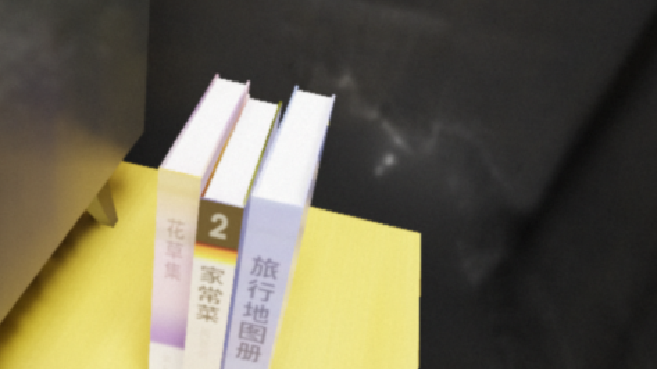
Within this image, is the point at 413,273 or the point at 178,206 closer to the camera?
the point at 178,206

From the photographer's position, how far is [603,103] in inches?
34.76

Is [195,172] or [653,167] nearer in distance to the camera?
[195,172]

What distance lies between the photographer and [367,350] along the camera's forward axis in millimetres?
622

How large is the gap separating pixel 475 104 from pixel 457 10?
0.140 meters

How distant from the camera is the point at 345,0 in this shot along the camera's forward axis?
0.807 m

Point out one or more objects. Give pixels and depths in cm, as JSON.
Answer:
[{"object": "blue book", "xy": [292, 140], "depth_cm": 45.7}]

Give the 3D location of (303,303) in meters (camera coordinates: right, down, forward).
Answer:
(-0.025, 0.120, 0.657)

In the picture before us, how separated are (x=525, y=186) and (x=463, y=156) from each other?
112 millimetres

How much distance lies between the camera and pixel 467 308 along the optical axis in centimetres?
111.3

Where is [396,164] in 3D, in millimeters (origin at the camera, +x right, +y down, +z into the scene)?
(98, -29, 943)

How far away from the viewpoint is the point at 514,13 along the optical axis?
0.797m

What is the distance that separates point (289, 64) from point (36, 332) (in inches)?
17.84

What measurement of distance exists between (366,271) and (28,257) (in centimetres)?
36.2

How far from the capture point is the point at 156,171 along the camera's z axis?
78.6 cm

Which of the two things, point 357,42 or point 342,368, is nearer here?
point 342,368

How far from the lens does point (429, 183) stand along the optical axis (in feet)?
3.154

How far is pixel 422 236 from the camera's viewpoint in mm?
1021
